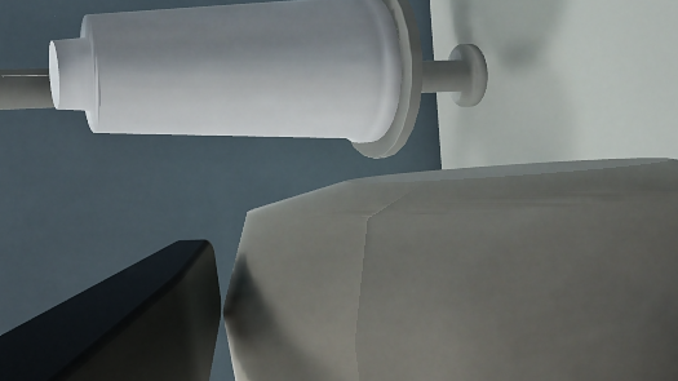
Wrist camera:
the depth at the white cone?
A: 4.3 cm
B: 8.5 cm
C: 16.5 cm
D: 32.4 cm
D
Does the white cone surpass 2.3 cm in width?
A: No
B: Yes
B
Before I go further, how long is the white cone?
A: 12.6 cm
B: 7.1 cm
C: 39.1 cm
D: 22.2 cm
A
